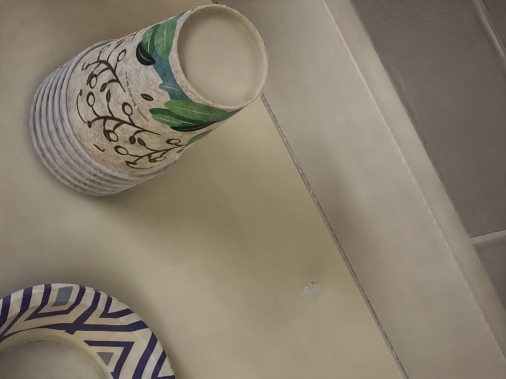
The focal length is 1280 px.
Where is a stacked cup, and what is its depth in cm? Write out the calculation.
Location: (116, 102)
Opposite edges: (144, 28), (188, 149)
Size in the image = sqrt((188 - 144)**2 + (149 - 28)**2) = 129 px
Physical size ~ 7.5 cm
Distance from the camera = focal length * physical size / size in the image = 1280 * 7.5 / 129 = 74.4 cm
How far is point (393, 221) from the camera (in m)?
0.859
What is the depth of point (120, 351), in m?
0.780
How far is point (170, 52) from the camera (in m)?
0.679
